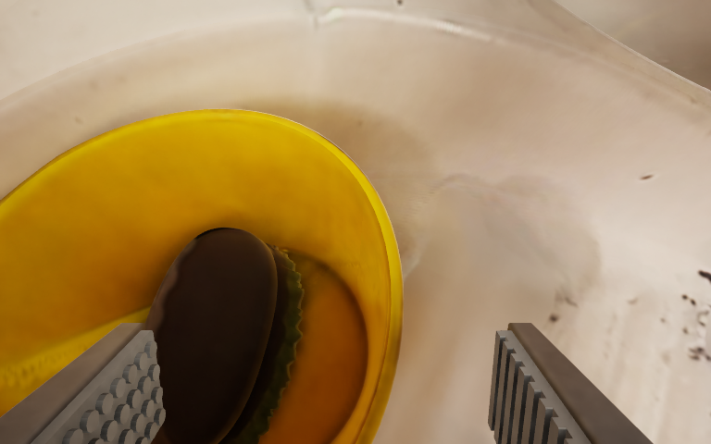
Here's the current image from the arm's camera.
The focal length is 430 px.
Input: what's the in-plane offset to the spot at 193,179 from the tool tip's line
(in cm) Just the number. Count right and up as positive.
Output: -7.2, 2.1
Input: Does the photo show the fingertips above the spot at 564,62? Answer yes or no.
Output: no
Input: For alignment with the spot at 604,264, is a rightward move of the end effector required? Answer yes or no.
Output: yes
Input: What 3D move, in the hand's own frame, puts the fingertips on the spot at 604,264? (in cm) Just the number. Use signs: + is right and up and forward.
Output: 15.0, -3.3, 15.1
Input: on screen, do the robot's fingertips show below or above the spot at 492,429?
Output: above
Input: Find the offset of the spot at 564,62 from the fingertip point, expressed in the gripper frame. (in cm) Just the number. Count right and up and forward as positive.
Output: 10.4, 7.5, 13.0
